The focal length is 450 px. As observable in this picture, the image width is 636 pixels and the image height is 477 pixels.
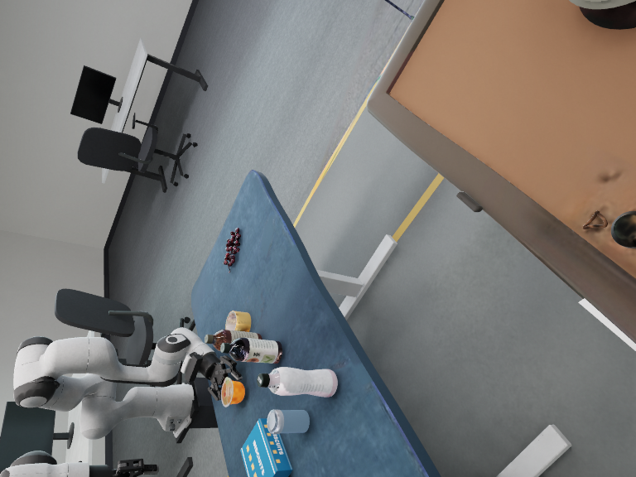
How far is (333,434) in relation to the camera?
1.08 m

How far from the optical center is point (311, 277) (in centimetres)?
130.7

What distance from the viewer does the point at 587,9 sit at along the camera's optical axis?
29.58 inches

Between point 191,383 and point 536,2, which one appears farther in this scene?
point 191,383

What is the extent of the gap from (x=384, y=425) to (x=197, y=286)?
1299 mm

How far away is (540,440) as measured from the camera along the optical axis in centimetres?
135.7

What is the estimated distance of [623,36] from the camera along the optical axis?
0.69 metres

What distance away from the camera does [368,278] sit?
2155 mm

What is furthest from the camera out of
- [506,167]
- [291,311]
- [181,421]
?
[181,421]

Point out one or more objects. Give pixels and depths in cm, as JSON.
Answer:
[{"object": "pink drink bottle", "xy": [280, 383], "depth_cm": 101.5}, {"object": "dark brown bottle", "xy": [252, 350], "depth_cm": 128.0}, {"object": "orange cup", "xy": [237, 394], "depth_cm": 144.0}, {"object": "cylindrical container", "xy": [292, 424], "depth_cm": 113.2}]

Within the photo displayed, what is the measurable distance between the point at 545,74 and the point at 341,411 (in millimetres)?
831

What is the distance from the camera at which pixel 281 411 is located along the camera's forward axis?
114.2cm

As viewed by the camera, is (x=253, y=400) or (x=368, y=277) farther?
(x=368, y=277)

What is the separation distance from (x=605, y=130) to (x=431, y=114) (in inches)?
15.19

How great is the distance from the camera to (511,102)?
2.747 feet

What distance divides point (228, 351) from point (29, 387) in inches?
23.30

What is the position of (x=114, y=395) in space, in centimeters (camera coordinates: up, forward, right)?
(-57.7, 165.1, -74.7)

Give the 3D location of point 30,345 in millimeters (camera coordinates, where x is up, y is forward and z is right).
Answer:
(-329, 1380, -884)
